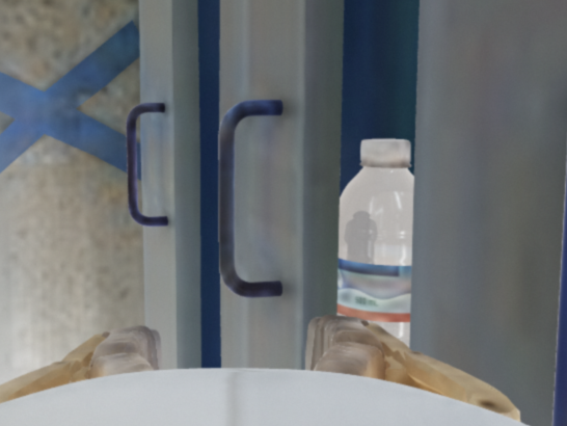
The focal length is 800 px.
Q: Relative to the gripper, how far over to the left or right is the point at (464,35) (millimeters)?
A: I'd say 67 millimeters to the right.
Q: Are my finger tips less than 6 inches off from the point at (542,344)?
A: Yes
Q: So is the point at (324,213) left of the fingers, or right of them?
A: Pretty sure it's right.
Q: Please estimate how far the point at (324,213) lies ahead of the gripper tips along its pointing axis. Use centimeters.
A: Roughly 17.1 centimeters.
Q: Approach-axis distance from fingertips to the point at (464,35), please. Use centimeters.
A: Approximately 4.5 centimeters.
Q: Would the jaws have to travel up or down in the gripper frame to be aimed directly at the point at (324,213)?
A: The gripper should go up.
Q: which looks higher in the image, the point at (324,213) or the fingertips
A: The point at (324,213) is higher in the image.
